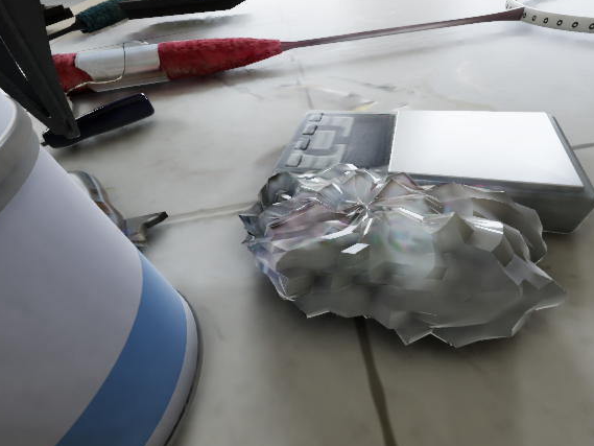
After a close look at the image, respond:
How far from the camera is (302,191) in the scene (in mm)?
91

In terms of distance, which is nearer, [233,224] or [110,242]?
[110,242]

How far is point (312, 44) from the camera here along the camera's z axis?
0.254 m

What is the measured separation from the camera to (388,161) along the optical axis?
11.7 centimetres

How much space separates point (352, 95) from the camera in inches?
7.86

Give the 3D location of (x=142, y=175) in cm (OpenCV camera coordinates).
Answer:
(-9.0, -2.8, 16.8)

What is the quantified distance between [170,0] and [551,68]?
0.471m

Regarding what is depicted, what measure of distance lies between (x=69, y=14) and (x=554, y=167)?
79.2 centimetres

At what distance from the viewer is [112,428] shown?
2.33 inches

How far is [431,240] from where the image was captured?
7.1cm

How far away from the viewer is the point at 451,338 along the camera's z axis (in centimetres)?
7.3

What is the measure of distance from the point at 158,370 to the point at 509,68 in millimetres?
266

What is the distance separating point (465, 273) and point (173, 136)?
0.193 metres

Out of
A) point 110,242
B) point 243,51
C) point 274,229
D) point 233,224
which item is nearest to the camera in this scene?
point 110,242

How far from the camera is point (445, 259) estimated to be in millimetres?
71

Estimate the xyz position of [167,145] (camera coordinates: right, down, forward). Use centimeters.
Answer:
(-8.5, -5.1, 18.8)

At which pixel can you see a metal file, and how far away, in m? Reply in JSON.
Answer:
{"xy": [141, 108], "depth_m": 0.205}

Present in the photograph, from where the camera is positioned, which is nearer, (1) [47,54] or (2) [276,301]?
(2) [276,301]

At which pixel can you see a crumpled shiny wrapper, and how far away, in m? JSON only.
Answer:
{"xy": [391, 250], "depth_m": 0.073}
